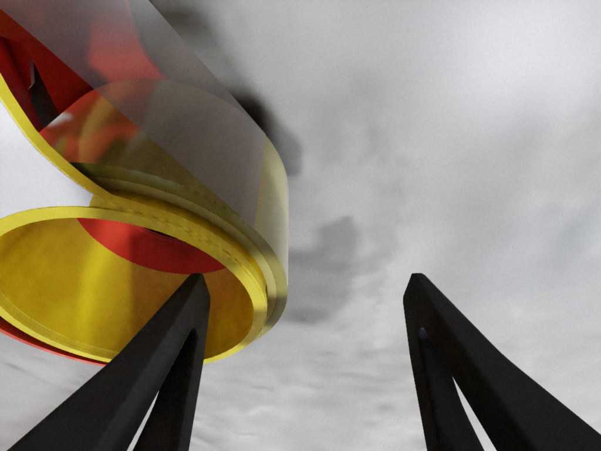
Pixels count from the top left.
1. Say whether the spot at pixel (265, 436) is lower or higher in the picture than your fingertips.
Lower
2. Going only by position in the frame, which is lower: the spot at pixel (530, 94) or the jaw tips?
The jaw tips
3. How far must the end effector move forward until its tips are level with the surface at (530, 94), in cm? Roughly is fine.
5 cm
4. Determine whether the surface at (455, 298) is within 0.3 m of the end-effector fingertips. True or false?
True
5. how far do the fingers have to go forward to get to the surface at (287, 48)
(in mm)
53 mm
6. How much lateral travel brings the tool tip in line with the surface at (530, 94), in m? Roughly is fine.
Right 0.08 m
